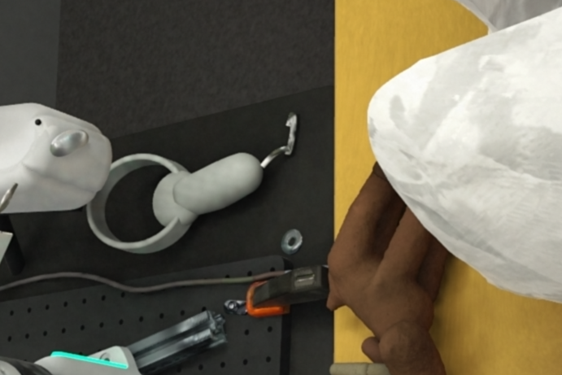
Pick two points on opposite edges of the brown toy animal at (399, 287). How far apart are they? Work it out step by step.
True size ≈ 8.5 cm
Endpoints: (329, 286), (439, 288)
Size in pixels = √((439 - 329)² + (288 - 286)²) = 110 px
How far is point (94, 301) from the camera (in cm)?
163.4
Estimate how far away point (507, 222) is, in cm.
106.1
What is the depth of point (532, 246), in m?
1.063
